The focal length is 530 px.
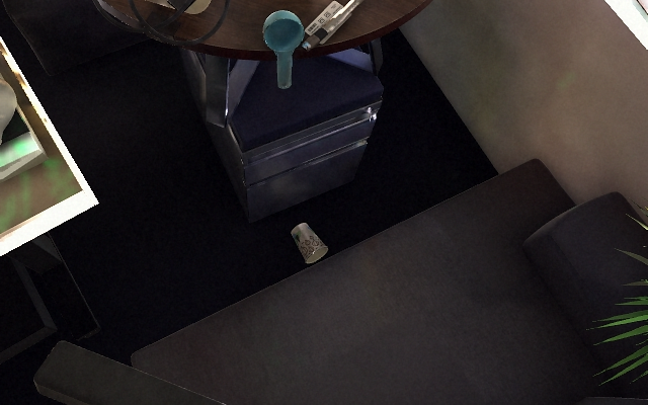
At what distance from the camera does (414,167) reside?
190.6cm

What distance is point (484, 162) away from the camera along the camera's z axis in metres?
1.829

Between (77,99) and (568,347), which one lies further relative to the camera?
(77,99)

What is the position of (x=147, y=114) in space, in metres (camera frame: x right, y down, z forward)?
(-0.633, -0.314, 1.889)

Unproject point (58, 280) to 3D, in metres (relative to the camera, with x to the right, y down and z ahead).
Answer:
(-0.783, 0.231, 1.553)

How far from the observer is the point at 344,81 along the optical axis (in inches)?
51.10

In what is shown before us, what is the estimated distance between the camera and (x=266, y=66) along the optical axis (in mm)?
1290

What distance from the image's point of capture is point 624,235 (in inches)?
49.20

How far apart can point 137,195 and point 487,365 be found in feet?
3.978

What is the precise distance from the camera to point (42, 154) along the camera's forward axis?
3.141 feet

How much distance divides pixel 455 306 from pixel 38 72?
165.6 cm

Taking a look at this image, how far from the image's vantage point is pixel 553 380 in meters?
1.286

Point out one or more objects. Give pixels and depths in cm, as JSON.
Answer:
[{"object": "teal scoop", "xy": [288, 29], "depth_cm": 80.0}, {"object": "paper cup", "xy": [308, 240], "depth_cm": 169.1}]

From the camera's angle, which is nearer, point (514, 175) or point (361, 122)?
point (361, 122)

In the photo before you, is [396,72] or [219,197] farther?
[396,72]

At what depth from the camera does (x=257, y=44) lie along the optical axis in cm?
80.1

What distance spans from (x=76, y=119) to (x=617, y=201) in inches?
67.44

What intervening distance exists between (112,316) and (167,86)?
33.15 inches
